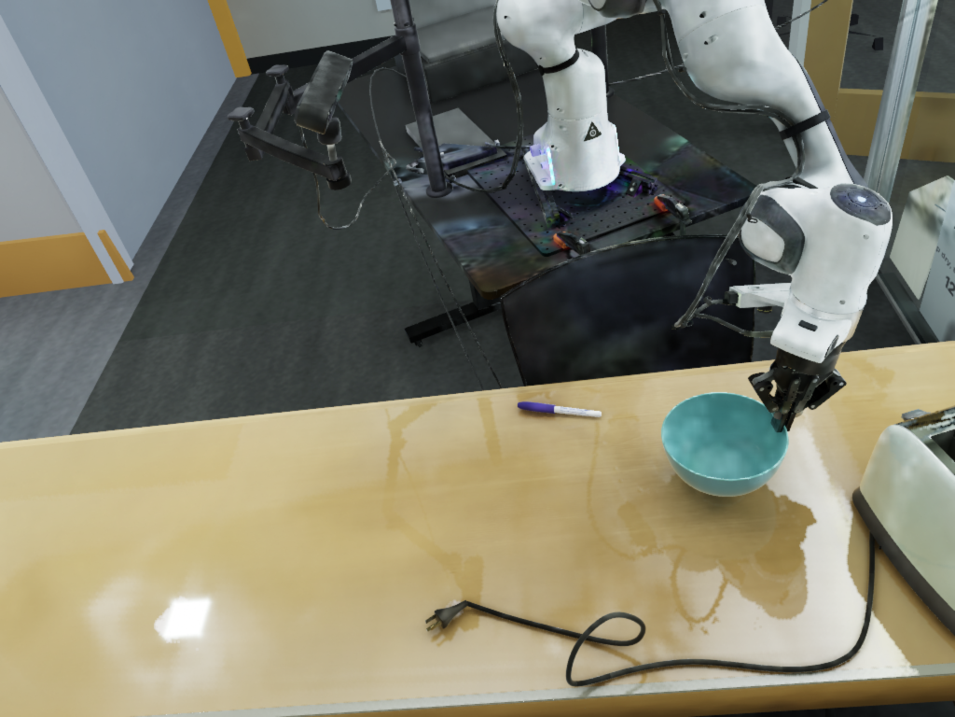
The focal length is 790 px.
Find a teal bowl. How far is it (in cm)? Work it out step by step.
Pixel: (712, 439)
Edges: (682, 401), (764, 483)
Apparent size = sqrt((764 - 682)^2 + (483 - 401)^2) = 116 px
Actual size: about 17.2 cm
Distance from the camera = focal length * actual size / apparent size = 790 * 17.2 / 116 = 117.1 cm
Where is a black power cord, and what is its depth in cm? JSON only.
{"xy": [446, 617], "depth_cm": 103.9}
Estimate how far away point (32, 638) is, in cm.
114.6
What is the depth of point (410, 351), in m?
2.747
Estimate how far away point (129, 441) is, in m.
1.428
